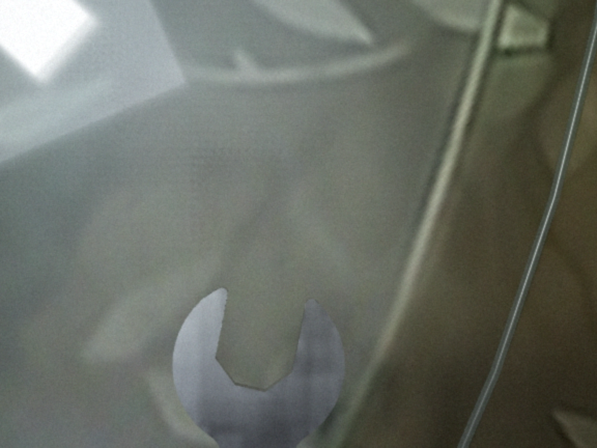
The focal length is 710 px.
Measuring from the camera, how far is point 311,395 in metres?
0.105

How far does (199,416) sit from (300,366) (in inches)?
0.66

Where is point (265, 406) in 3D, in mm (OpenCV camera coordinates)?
(-5, 27, 105)

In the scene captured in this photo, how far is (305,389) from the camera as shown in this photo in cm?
10.5

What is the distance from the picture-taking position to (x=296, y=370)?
105 millimetres

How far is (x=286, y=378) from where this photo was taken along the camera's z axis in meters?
0.105

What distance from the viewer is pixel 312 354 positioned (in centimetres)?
10.5

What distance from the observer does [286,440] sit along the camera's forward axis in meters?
0.105

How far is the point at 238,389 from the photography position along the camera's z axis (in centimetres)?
10.5

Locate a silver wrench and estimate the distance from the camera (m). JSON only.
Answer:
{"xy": [219, 409], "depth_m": 0.104}

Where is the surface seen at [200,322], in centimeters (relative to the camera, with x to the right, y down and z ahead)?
(-1.5, 1.5, 10.4)

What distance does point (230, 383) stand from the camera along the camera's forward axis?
0.343ft
